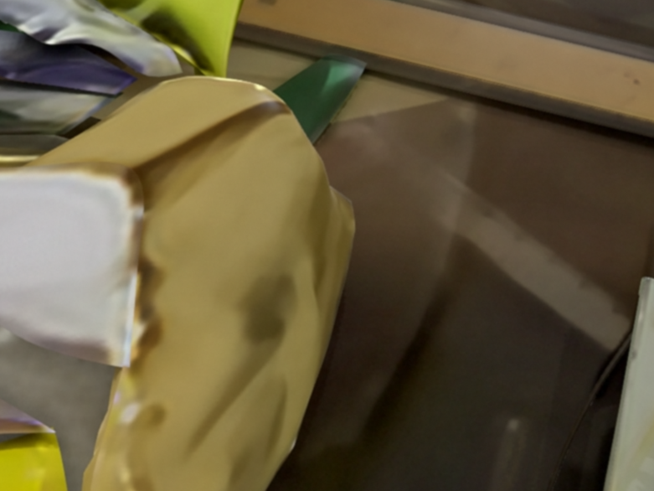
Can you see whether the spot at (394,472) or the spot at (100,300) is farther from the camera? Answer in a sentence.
It's the spot at (394,472).
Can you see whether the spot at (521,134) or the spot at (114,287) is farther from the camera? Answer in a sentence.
It's the spot at (521,134).
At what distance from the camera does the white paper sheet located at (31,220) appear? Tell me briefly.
Somewhere near 39.2 cm.
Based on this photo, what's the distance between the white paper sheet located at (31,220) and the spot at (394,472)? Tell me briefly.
About 25.4 cm.
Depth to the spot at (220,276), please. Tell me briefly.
Maybe 39.0 cm.
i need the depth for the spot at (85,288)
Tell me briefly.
Close to 38.6 cm.
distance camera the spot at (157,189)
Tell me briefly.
Maybe 39.0 cm.
